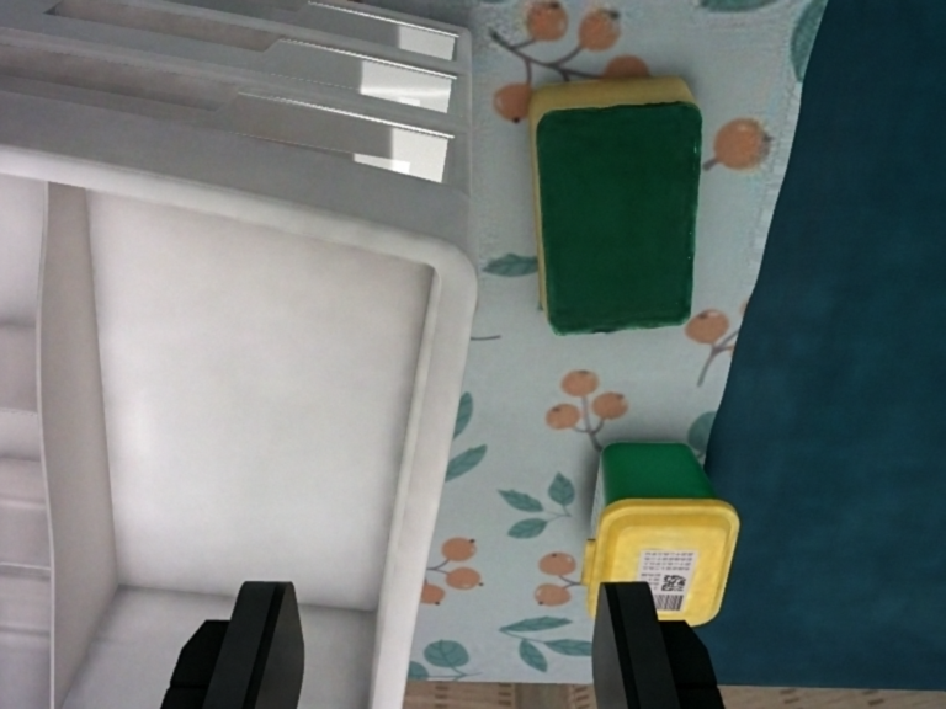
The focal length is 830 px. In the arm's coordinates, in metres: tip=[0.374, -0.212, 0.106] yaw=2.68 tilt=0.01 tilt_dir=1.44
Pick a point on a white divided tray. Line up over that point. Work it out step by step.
White divided tray: pixel (72, 528)
Spot straight below the gripper: (454, 381)
Error right in the image ~ -0.100 m
Error up in the image ~ -0.051 m
Image right, in the arm's axes = (cos(yaw), sin(yaw)) = (cos(2.68), sin(2.68)) = (-0.895, 0.445)
Image up, in the arm's axes = (-sin(yaw), cos(yaw)) = (-0.445, -0.895)
Move = error right * image right + error up * image up = -0.100 * (-0.895, 0.445) + (-0.051) * (-0.445, -0.895) = (0.112, 0.001) m
Goal = tip + move = (0.374, -0.212) + (0.112, 0.001) = (0.486, -0.211) m
Distance to move = sqrt(0.112**2 + 0.001**2) = 0.112 m
Already lined up (within 0.02 m)? 0.112 >= 0.02, so no
